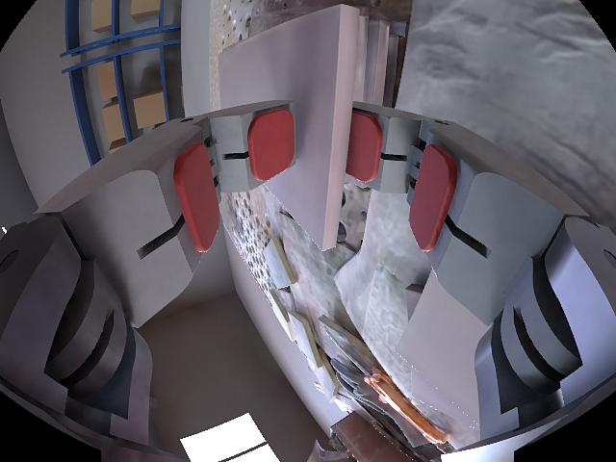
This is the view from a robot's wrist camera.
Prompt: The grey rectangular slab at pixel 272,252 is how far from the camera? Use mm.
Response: 508 mm

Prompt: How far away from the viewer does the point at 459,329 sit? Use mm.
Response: 114 mm

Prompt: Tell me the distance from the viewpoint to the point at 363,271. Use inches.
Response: 8.9 in

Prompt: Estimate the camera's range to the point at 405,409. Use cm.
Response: 21.0 cm

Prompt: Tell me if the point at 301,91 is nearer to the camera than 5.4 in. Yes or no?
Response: yes

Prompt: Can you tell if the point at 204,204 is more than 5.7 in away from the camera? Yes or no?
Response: no

